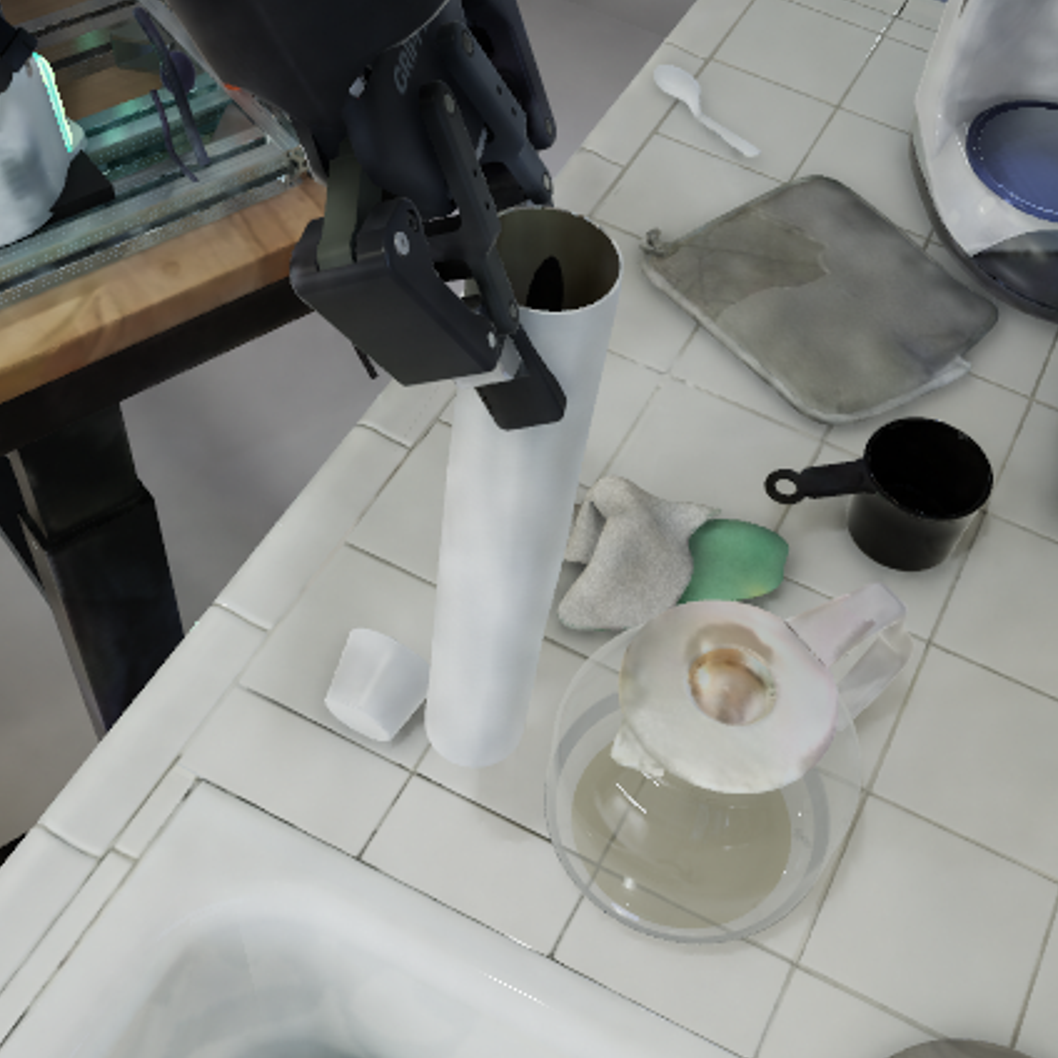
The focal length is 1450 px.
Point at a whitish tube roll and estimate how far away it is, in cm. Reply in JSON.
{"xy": [510, 580], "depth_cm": 50.4}
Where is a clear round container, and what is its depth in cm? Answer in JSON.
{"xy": [759, 784], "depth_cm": 63.0}
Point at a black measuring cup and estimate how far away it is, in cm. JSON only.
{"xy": [889, 520], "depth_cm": 84.8}
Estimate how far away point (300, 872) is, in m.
0.737
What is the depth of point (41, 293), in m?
1.033
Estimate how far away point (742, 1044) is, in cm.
71.0
